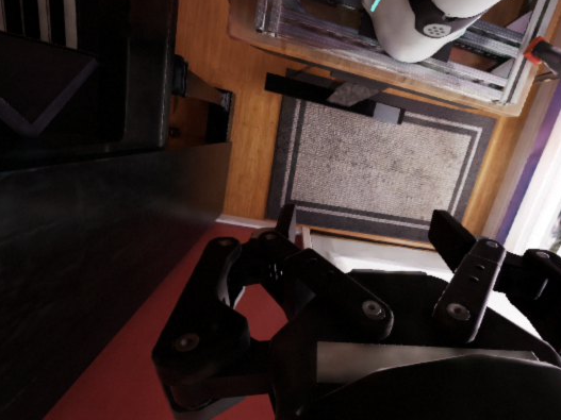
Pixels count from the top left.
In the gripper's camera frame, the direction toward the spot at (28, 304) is down.
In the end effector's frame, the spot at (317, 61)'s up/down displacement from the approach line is 4.9in up.
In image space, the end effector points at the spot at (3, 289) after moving down.
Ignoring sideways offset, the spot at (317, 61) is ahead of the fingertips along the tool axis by 15.7in.
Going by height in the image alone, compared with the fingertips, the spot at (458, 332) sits lower.
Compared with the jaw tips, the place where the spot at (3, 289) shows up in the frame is lower.
